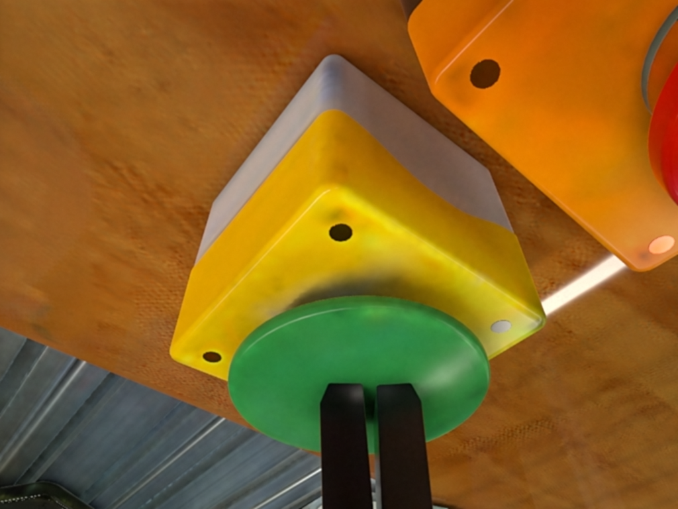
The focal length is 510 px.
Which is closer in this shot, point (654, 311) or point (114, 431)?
point (654, 311)

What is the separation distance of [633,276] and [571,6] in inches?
6.43

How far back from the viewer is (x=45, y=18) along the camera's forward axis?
0.455 feet

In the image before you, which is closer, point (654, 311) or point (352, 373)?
point (352, 373)

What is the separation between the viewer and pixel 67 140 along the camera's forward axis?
16.3cm

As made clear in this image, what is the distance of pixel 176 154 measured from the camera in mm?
167

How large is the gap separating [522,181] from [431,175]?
0.060 m

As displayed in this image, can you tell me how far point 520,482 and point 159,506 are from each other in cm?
24.7

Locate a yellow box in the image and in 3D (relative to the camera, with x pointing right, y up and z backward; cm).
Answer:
(347, 262), at (0.2, -0.2, -10.9)

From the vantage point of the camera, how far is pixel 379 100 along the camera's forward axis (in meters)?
0.141

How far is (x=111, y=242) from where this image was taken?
19.2 cm

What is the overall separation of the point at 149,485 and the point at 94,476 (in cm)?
3.5

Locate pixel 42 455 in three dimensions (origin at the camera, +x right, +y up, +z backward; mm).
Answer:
(-190, -129, -325)

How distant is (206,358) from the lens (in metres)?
0.132

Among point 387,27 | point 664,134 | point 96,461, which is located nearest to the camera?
point 664,134

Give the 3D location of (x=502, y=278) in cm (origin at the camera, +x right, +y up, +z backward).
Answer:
(3.8, -0.6, -11.9)

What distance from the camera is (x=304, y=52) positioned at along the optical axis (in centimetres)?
14.5

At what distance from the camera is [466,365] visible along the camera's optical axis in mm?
107
